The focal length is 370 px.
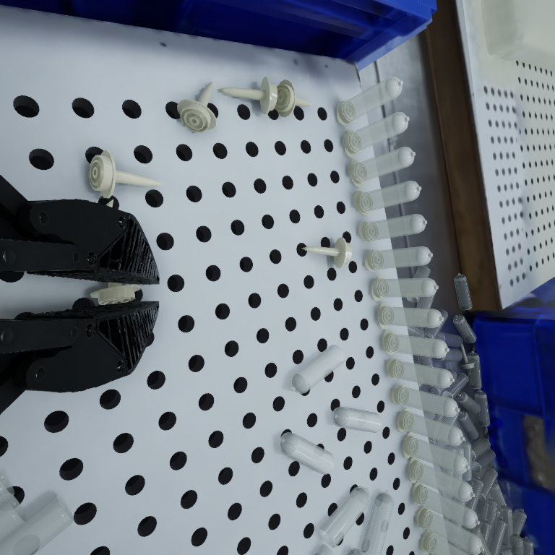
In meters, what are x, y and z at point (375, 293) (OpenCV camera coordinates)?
(0.082, 0.014, 0.308)

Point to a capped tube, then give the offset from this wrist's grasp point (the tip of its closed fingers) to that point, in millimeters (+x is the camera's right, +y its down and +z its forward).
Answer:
[460, 539], offset (220, 209, 107)

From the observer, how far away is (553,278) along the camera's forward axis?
2.000 feet

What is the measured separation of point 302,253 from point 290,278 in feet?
0.082

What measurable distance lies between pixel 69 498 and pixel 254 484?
108 mm

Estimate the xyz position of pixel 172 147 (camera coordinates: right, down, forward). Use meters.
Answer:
(-0.061, -0.076, 0.213)

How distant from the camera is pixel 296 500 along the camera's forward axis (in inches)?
10.49

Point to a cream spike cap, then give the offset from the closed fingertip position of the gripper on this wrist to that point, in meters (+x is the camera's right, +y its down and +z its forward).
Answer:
(105,168), offset (-0.014, -0.060, -0.023)

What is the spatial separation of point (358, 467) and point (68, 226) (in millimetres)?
278

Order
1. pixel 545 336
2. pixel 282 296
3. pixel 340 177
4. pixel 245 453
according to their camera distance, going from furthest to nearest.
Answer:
pixel 545 336 > pixel 340 177 > pixel 282 296 > pixel 245 453

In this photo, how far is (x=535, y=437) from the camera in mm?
470

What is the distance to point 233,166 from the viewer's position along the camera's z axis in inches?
9.30

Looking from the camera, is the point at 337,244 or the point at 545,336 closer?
the point at 337,244

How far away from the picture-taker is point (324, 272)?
280 mm

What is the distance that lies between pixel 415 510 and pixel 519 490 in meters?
0.276

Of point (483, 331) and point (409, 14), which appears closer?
point (409, 14)

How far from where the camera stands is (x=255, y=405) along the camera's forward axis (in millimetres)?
239

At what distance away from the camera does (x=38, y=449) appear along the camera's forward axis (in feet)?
0.556

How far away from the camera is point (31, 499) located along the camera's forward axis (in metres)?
0.167
